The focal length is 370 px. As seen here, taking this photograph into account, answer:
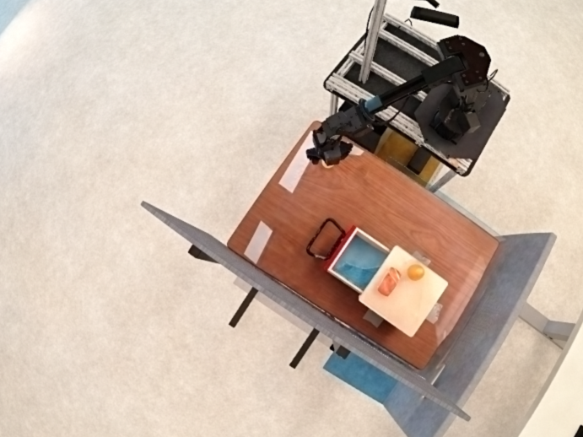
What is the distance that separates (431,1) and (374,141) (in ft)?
2.061

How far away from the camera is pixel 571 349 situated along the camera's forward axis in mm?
710

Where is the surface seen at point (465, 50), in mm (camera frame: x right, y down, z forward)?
(276, -285, 528)

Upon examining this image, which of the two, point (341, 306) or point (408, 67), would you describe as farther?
point (408, 67)

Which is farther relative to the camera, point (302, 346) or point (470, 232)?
point (302, 346)

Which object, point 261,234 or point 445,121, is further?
point 261,234

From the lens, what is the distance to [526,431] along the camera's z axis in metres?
0.682

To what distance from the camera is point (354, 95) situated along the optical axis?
93.4 cm

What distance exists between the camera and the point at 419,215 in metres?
0.874

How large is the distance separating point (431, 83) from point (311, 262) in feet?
1.603

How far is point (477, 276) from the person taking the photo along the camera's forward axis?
83.6 centimetres

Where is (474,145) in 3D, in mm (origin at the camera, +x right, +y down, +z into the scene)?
(466, -198, 872)

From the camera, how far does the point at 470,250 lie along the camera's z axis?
84.9cm

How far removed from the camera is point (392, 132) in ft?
4.670

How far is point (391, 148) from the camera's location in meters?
1.412

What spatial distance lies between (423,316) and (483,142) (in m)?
0.487

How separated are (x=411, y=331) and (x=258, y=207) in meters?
0.456
